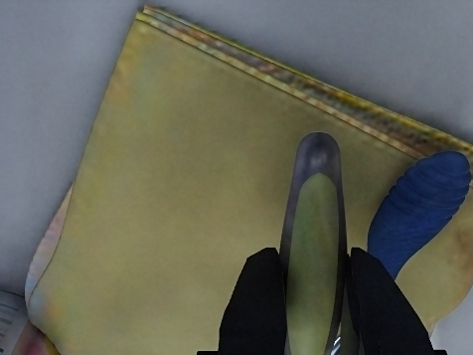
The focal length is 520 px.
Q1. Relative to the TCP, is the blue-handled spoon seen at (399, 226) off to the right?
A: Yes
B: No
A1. A: Yes

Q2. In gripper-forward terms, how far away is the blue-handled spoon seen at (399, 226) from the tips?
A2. 20 millimetres

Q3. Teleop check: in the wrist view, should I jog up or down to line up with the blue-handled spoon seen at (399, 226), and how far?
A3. 5 millimetres up

